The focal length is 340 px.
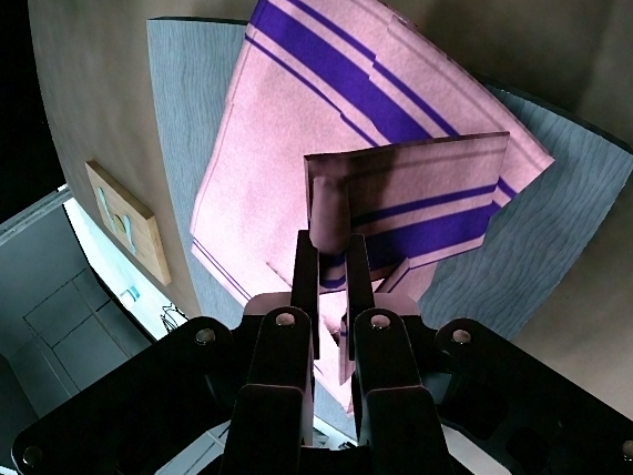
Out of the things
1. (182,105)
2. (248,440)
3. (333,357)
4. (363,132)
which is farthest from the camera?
(333,357)

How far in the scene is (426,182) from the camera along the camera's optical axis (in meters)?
0.122

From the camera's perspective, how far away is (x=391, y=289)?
0.144 m

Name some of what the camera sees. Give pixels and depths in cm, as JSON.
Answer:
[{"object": "wooden cutting board", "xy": [141, 232], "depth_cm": 69.8}]

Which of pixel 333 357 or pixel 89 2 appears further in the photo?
pixel 89 2

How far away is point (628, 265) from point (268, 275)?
316 millimetres

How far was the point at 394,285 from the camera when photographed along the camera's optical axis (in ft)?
0.472

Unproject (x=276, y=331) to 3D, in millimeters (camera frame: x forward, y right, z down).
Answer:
(73, -9, 21)

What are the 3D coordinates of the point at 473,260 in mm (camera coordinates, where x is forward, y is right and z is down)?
(185, 93, 14)

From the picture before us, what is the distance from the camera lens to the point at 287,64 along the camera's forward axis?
179mm

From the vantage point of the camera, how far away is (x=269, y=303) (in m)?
0.088

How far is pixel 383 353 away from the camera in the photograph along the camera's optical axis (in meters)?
0.066

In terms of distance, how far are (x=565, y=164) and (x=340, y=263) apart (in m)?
0.118

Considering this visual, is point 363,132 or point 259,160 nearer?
point 363,132

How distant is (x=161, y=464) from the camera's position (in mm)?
63

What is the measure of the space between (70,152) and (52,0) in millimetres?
510

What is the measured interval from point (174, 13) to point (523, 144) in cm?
40.3

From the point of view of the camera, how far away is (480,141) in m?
0.118
